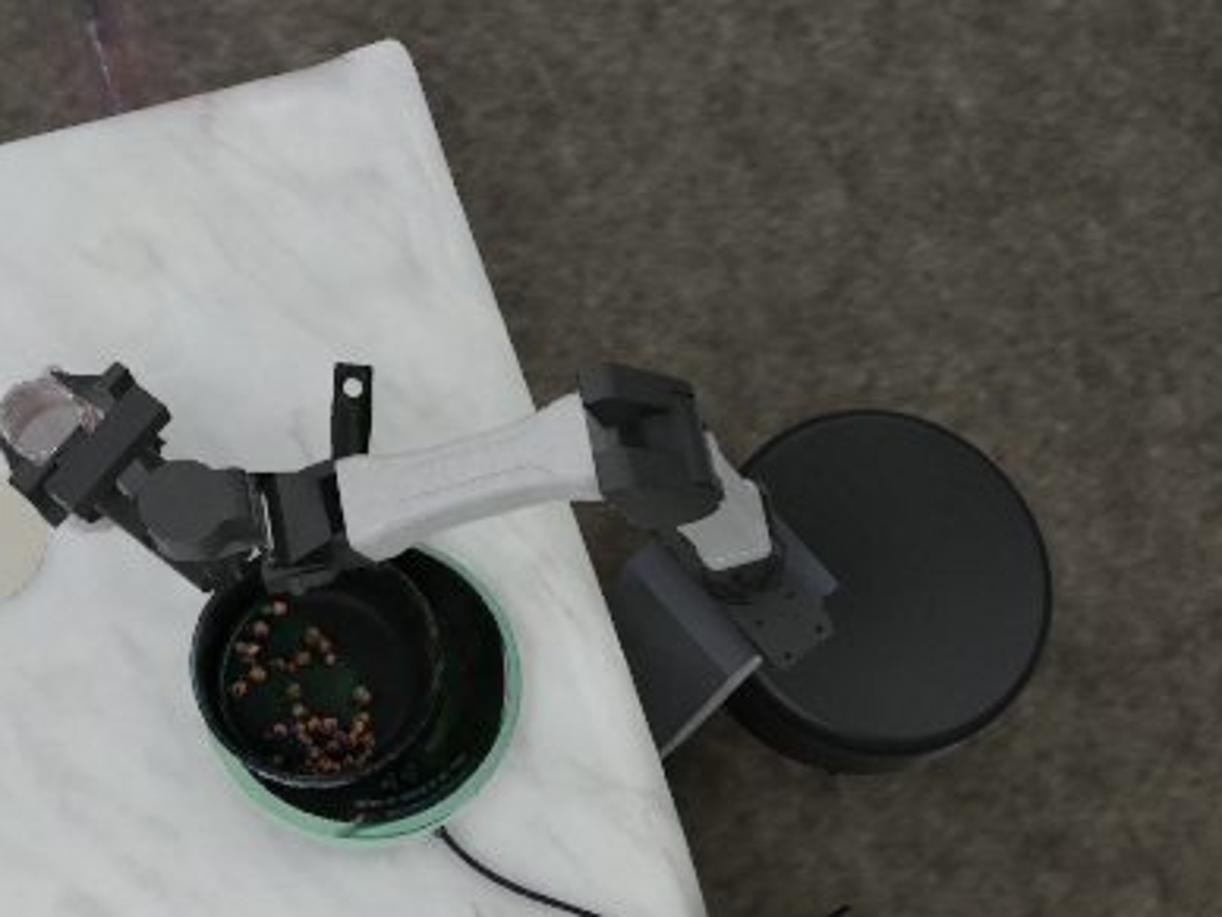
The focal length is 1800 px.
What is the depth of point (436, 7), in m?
2.54
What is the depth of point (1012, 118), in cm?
266.1
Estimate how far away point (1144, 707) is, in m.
2.47
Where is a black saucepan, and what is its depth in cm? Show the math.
Position in the image: (363, 606)
Endpoints: (189, 666), (440, 679)
Apparent size = √((440 − 189)² + (679 − 666)²) = 251 px
Physical size ≈ 19.5 cm
Depth = focal length × physical size / apparent size = 1800 × 19.5 / 251 = 139.8 cm
